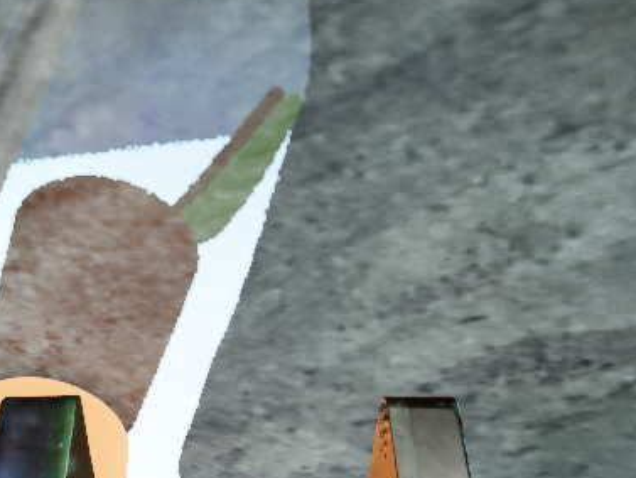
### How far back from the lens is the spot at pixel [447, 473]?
The depth is 96 millimetres.

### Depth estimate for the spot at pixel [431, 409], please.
I'd estimate 100 millimetres.

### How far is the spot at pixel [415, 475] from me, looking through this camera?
Roughly 95 millimetres from the viewpoint.

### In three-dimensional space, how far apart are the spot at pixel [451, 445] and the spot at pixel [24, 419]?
The distance is about 38 millimetres.

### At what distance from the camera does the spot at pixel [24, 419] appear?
I'd say 97 millimetres.

